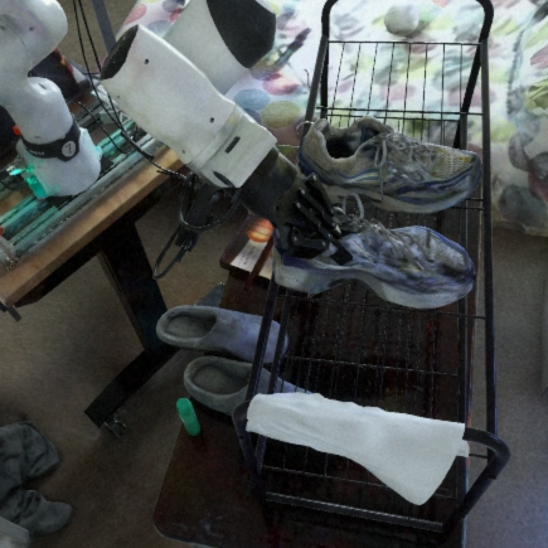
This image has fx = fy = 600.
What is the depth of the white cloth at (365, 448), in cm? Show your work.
Real size ≈ 21.6 cm
Edges: (247, 424), (450, 466)
Apparent size = √((450 - 247)² + (466 - 424)²) = 207 px
Distance from the camera = focal length × real size / apparent size = 600 × 21.6 / 207 = 62.6 cm
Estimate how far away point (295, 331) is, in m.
1.16
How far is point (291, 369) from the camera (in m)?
1.11
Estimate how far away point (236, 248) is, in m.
1.26
